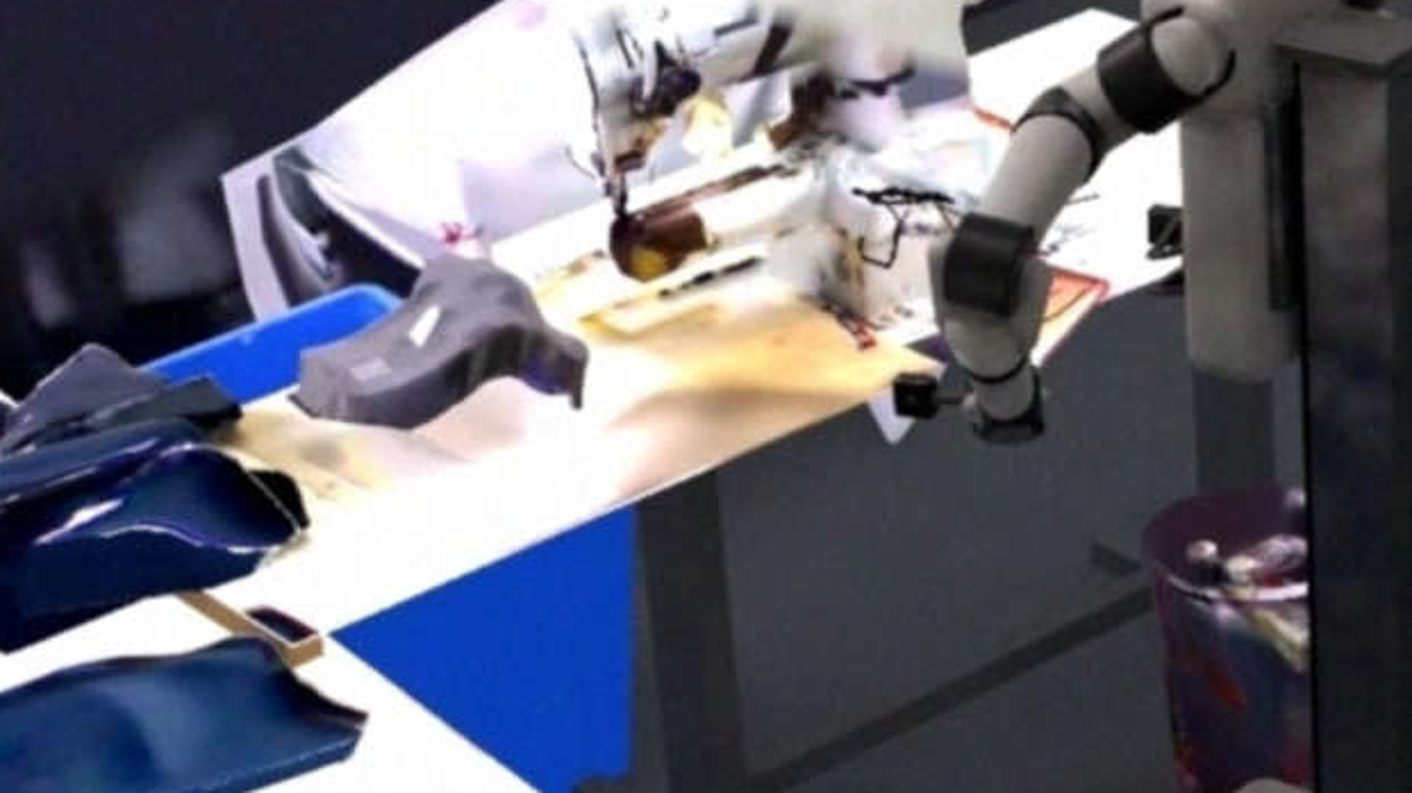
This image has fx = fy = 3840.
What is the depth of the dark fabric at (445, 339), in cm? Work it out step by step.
True size ≈ 26.1 cm
Opposite edges: (300, 357), (552, 326)
Size in the image = √((552 - 300)² + (357 - 326)²) = 254 px
Depth = focal length × true size / size in the image = 3840 × 26.1 / 254 = 394.6 cm
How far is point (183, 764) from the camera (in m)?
3.465
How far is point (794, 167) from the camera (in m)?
4.136
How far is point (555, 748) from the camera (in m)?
4.764
